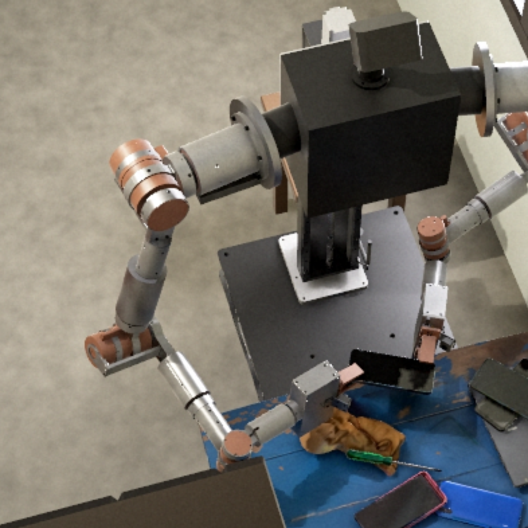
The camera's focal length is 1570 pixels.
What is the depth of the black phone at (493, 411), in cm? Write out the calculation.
Physical size: about 7.5 cm
Edges: (480, 401), (510, 425)
Size in pixels = sqrt((510 - 480)^2 + (425 - 401)^2) = 38 px
Distance from the camera = focal length * physical size / size in pixels = 1570 * 7.5 / 38 = 309.9 cm
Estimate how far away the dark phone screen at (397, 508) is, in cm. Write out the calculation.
Physical size: about 7.5 cm
Edges: (388, 493), (407, 525)
Size in pixels = sqrt((407 - 388)^2 + (525 - 493)^2) = 37 px
Distance from the camera = focal length * physical size / size in pixels = 1570 * 7.5 / 37 = 318.2 cm
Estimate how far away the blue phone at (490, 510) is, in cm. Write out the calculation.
Physical size: about 14.3 cm
Edges: (447, 499), (519, 518)
Size in pixels = sqrt((519 - 447)^2 + (518 - 499)^2) = 74 px
Distance from the camera = focal length * physical size / size in pixels = 1570 * 14.3 / 74 = 303.4 cm
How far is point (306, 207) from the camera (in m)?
2.954
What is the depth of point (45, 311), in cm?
411.6
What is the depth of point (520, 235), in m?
4.074
